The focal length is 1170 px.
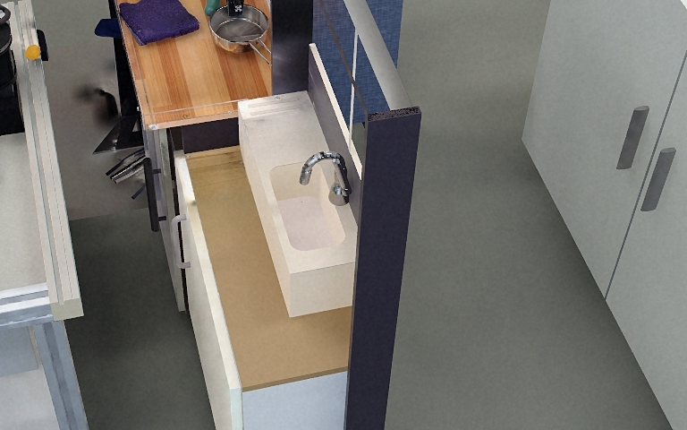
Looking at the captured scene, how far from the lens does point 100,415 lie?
2048 mm

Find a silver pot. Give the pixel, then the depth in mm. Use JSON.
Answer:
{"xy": [222, 27], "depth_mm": 1940}

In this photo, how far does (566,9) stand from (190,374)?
3.136 ft

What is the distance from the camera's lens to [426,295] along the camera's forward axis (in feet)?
7.39

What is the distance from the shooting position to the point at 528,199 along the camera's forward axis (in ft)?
7.97

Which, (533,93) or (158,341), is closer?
(158,341)

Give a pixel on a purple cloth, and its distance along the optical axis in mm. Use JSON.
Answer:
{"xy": [154, 18], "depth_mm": 1938}

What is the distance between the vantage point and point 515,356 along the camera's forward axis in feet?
7.10

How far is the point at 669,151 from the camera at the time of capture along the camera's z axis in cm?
183.6

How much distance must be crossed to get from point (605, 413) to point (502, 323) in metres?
0.26

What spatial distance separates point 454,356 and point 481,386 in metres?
0.08

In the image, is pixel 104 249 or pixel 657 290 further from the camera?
pixel 104 249

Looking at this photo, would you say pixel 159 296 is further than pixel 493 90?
No

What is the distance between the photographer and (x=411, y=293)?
2.25 meters

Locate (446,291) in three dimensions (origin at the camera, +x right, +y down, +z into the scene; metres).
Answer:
(0.200, 0.148, 2.260)

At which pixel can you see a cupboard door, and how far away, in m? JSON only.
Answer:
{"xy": [229, 410], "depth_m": 1.643}

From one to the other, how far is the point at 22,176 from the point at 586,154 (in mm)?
1022

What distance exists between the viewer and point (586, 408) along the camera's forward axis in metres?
2.09

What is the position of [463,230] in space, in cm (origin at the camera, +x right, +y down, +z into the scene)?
(24.3, 3.2, 236.6)

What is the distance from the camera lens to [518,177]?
247.1cm
